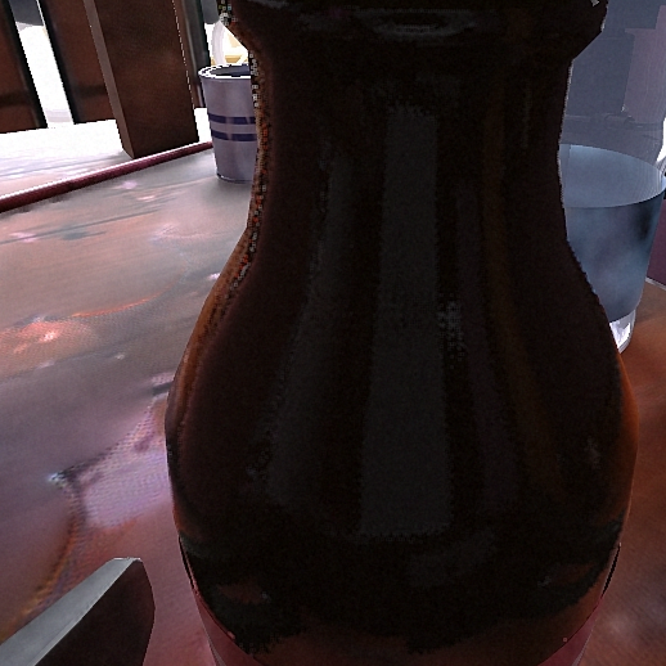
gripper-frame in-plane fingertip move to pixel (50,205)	211 mm left and 17 mm down
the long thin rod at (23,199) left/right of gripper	Left
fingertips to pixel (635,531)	71 mm
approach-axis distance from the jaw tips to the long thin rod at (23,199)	245 mm
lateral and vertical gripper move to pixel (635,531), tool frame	52 mm right and 31 mm down
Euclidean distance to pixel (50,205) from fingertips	328 mm
